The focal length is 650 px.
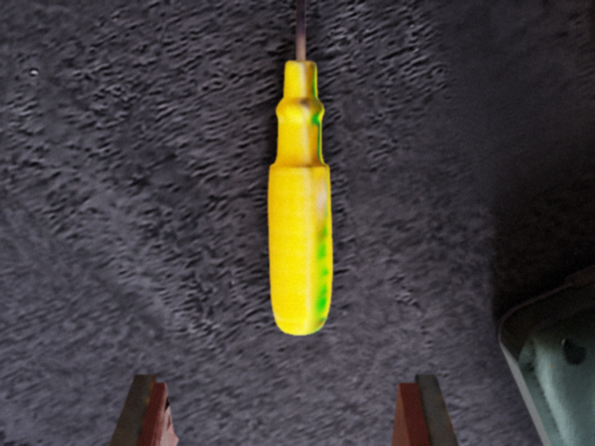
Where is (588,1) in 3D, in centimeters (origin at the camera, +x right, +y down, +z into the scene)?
(7.6, -5.8, 16.9)

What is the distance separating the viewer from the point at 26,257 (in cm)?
17.9

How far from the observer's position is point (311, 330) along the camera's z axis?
0.169 m

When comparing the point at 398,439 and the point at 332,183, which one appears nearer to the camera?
the point at 398,439

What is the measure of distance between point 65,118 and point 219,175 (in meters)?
0.044

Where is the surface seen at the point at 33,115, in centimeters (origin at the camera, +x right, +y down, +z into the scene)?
(-7.1, -2.9, 17.3)

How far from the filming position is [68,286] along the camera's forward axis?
18.1 cm

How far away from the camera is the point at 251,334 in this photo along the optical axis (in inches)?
7.22

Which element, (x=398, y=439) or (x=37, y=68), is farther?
(x=37, y=68)

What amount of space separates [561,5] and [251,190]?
95 mm

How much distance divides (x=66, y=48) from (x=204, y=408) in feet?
0.348

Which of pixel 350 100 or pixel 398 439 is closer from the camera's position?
pixel 398 439

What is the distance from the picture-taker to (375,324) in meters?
0.184

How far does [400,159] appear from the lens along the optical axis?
0.581 ft

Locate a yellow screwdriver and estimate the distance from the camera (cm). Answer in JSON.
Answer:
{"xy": [286, 212], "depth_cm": 16.3}

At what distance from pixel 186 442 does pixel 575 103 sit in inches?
5.70

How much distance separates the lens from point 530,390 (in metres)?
0.163

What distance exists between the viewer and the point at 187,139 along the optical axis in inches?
6.86
